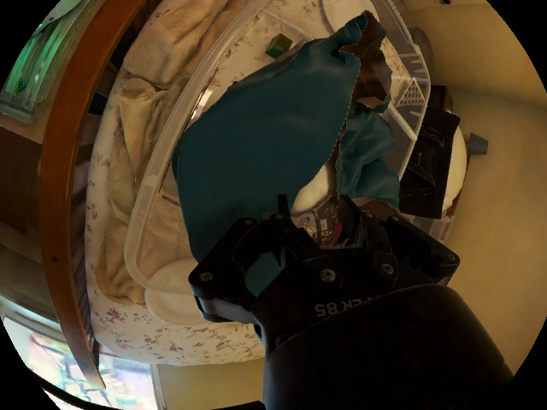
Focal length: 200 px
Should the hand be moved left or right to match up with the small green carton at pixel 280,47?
left
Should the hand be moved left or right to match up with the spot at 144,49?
left
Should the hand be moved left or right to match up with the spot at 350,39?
right
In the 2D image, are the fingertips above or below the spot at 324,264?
above
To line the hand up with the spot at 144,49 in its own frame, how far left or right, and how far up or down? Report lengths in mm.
251 mm to the left, then 218 mm up
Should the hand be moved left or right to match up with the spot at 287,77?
left
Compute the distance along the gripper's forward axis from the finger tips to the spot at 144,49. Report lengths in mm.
166 mm
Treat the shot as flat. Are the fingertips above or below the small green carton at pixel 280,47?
below
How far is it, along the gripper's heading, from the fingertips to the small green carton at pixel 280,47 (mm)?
299 mm
